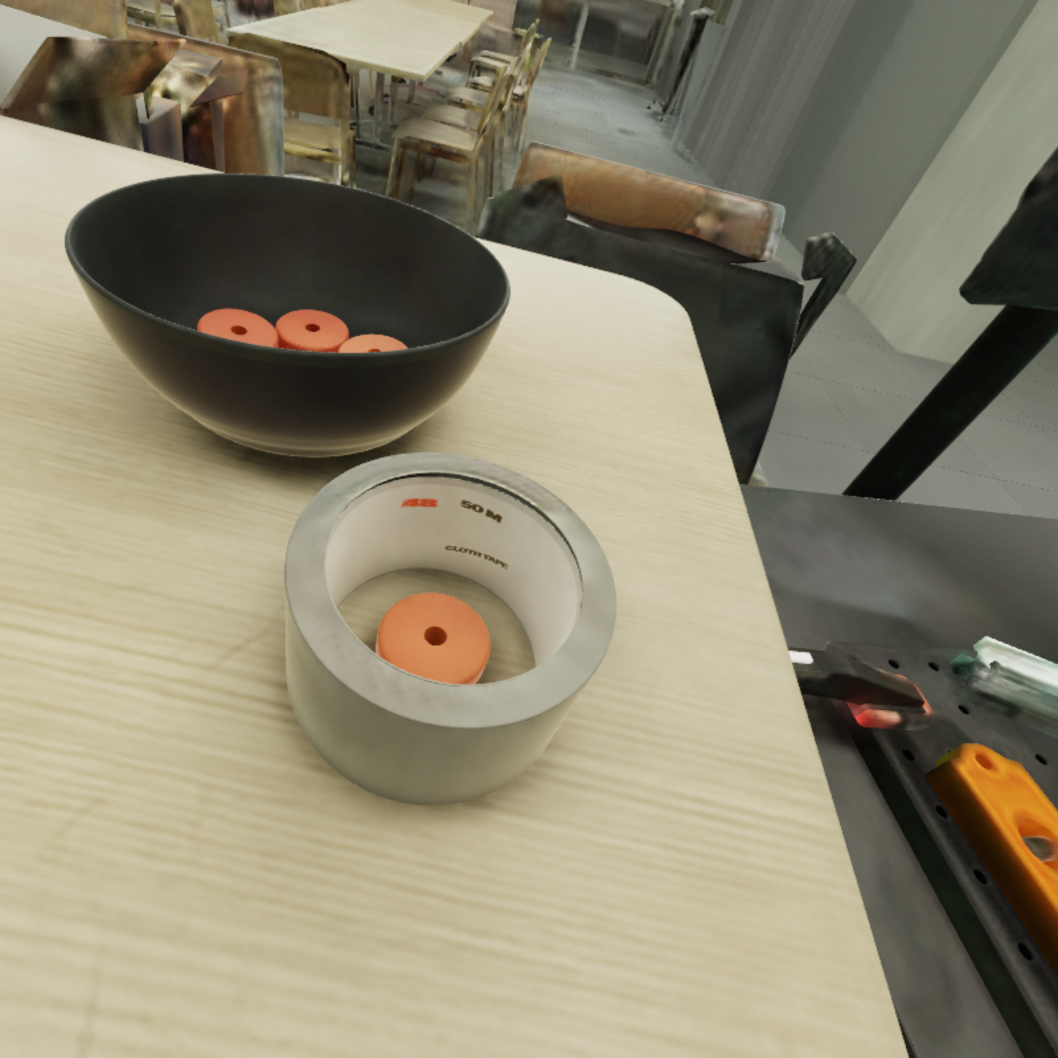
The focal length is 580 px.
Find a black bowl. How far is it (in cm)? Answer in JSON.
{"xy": [217, 236], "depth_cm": 29.1}
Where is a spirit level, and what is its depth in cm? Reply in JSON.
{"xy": [993, 786], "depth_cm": 25.2}
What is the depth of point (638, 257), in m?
0.69
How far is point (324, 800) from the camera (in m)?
0.16
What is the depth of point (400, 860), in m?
0.15
